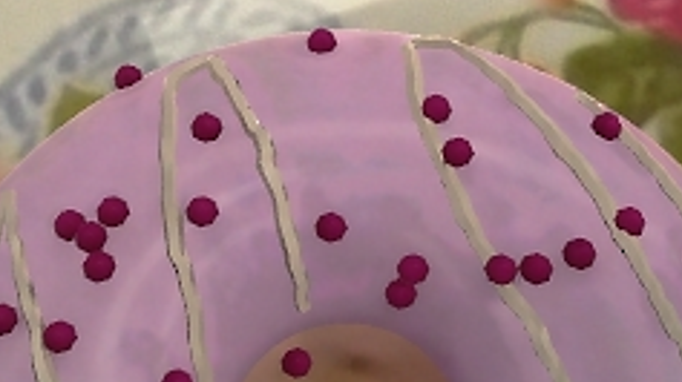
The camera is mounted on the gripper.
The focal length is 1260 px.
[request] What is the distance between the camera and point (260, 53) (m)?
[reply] 0.099 metres
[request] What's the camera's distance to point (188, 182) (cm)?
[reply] 9.2 centimetres
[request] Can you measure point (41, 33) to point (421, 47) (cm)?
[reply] 5.0 centimetres
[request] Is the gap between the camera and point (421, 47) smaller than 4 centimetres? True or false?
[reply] false
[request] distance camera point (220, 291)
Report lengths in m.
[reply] 0.091 metres
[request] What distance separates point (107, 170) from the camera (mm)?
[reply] 93 millimetres
